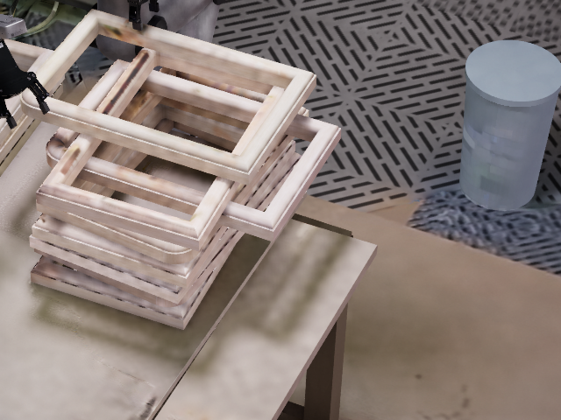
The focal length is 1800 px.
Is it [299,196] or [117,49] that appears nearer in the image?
[299,196]

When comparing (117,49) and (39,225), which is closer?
(39,225)

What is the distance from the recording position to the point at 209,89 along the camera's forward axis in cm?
347.4

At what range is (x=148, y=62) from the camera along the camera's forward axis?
11.420 ft

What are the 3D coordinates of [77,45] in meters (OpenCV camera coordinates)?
(-0.390, -0.317, 3.450)

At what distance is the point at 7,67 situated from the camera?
321.5 centimetres

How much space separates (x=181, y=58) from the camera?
11.412ft

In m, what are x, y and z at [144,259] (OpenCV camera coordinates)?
(-0.247, 0.090, 3.249)

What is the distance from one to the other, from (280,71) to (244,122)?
195 millimetres

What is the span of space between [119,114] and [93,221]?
9.74 inches

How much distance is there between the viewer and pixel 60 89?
380.9 centimetres

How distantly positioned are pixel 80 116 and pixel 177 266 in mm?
332

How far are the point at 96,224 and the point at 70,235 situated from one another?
0.201ft

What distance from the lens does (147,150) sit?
3262mm

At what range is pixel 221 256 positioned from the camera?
11.158 feet

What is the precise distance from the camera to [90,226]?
128.90 inches

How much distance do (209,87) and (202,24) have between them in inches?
22.42

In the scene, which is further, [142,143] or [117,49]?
[117,49]

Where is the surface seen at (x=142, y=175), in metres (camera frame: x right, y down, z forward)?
(-0.253, -0.063, 3.288)

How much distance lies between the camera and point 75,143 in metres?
3.290

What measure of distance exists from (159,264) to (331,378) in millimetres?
695
